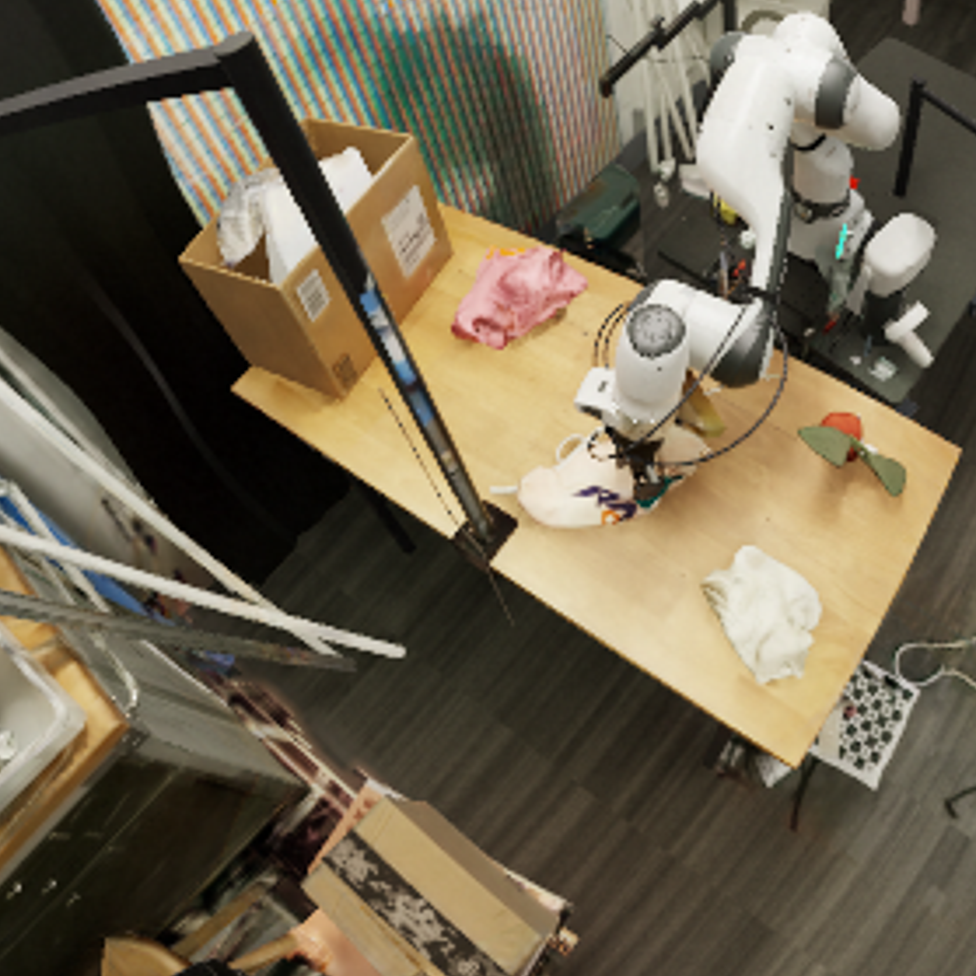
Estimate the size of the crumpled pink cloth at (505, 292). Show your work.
True span ≈ 26.2 cm
Endpoints: (451, 333), (565, 248)
Span in pixels = √((565 - 451)² + (333 - 248)²) = 142 px
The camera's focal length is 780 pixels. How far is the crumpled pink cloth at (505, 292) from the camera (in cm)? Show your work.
Distance = focal length × true span / span in pixels = 780 × 26.2 / 142 = 143.9 cm
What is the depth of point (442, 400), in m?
1.360
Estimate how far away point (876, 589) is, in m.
1.014
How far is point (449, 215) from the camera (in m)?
1.580
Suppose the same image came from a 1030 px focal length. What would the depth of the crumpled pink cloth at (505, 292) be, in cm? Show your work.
Distance = focal length × true span / span in pixels = 1030 × 26.2 / 142 = 190.0 cm
